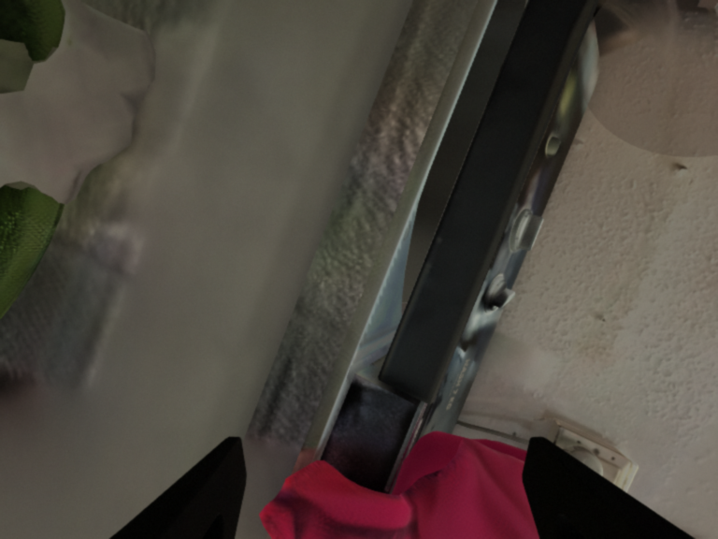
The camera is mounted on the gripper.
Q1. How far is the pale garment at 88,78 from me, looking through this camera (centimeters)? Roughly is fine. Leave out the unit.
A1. 22

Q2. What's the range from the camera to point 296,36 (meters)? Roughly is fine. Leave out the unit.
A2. 0.20

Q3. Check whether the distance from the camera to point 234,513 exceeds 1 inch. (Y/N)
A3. Y.

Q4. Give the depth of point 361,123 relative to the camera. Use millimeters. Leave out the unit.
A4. 188

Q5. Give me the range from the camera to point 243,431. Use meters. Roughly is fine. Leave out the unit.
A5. 0.20

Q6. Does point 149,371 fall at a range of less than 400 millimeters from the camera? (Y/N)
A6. Y.

